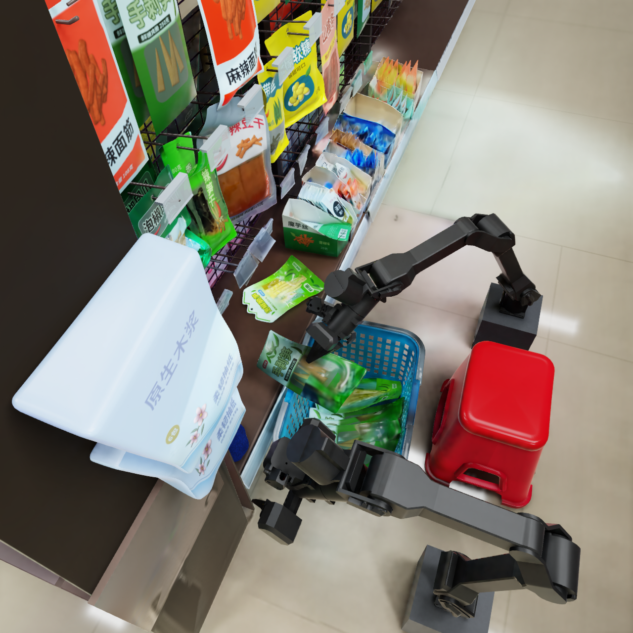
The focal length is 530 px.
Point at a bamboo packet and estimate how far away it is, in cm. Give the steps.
Position in the image: (277, 361)
Edges: (264, 346), (352, 392)
Span in pixels = √((352 - 264)² + (392 - 346)²) = 99 px
Physical span ≈ 22.7 cm
Distance = focal length × physical span / span in pixels = 530 × 22.7 / 99 = 121.5 cm
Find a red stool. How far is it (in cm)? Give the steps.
Position in the image: (476, 433)
Edges: (475, 486), (511, 346)
Span in pixels = √((511 - 475)² + (486 - 346)²) = 145 px
Physical span ≈ 33.4 cm
Distance = focal length × physical span / span in pixels = 530 × 33.4 / 145 = 122.1 cm
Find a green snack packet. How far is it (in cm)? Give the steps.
Position in the image: (288, 282)
Edges: (251, 313), (310, 270)
Span in pixels = √((310 - 251)² + (313 - 270)²) = 73 px
Physical span ≈ 20.1 cm
Distance = focal length × physical span / span in pixels = 530 × 20.1 / 73 = 145.9 cm
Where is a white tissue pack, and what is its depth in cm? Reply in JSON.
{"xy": [162, 339], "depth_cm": 47.3}
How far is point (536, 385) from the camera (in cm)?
116.0
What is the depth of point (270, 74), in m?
1.09
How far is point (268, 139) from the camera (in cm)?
110.8
